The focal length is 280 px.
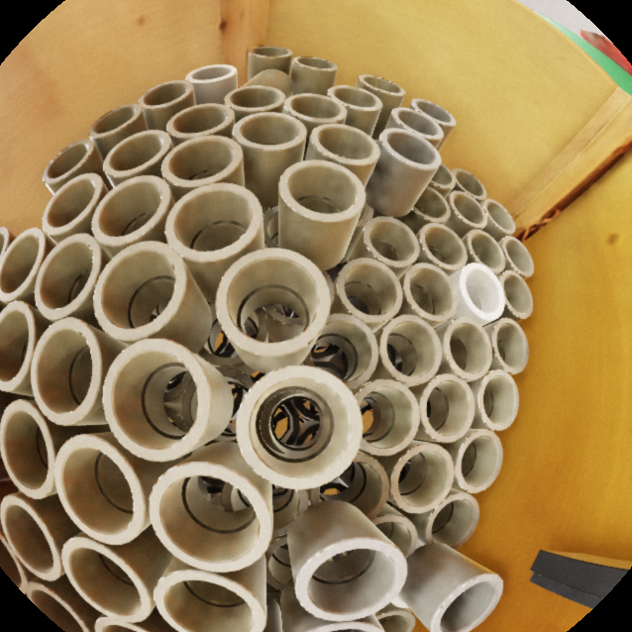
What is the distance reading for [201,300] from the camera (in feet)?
0.292

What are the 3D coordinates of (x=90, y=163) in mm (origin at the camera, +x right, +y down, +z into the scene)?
(-105, -71, 85)

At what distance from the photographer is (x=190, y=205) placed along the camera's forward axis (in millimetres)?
82

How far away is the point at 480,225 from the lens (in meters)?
0.148

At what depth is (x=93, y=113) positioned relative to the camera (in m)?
0.085

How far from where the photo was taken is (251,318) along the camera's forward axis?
127 millimetres

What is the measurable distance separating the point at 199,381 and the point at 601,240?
0.638 feet

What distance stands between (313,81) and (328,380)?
0.606 ft

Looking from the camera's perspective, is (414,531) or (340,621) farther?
(414,531)

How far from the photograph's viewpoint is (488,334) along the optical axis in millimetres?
128

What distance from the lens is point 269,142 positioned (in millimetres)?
118

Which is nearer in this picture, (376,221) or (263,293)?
(263,293)

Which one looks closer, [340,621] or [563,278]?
[340,621]

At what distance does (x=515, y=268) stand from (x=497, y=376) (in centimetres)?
7.3

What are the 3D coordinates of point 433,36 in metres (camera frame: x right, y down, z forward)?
(0.071, -0.170, 0.096)

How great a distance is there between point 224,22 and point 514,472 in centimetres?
32.4

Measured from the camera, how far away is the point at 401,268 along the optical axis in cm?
13.0
